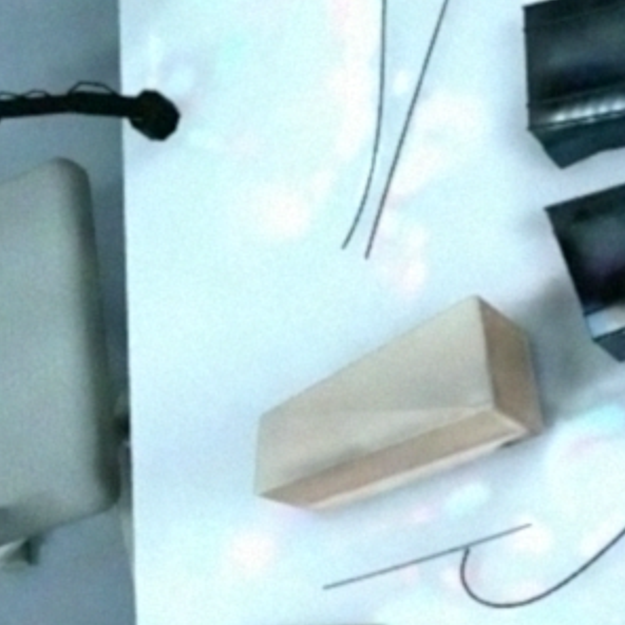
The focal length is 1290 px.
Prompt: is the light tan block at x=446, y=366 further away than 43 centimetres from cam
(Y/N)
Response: Y.

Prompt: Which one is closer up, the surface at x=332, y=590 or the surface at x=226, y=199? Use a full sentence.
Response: Of the surface at x=226, y=199 and the surface at x=332, y=590, the one nearer the lens is the surface at x=332, y=590.

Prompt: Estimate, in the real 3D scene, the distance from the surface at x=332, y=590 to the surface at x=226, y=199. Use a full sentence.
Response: As the crow flies, the surface at x=332, y=590 to the surface at x=226, y=199 is 36.7 centimetres.

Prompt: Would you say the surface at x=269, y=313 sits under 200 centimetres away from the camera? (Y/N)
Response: Y.

